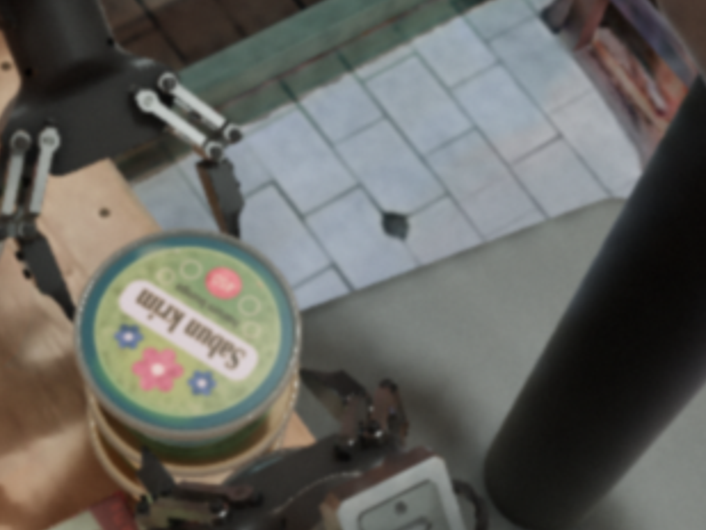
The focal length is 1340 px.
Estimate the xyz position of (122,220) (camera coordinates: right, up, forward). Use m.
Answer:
(-0.154, 0.029, 0.898)

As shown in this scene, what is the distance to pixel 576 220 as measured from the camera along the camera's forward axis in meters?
1.584

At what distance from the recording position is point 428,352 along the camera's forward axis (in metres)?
1.489

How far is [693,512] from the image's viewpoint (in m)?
1.431

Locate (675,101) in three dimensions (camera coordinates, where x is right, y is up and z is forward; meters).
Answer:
(0.476, 0.240, 1.991)

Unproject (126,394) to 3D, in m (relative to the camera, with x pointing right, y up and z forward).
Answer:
(-0.110, -0.063, 0.650)

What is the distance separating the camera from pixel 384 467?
17.63 inches

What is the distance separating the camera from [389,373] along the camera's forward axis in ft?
4.833

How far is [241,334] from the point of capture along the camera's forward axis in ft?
2.200

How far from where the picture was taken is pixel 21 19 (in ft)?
2.056

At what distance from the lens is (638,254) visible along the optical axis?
0.922 meters

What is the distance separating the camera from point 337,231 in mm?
1838

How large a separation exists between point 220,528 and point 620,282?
0.484 metres
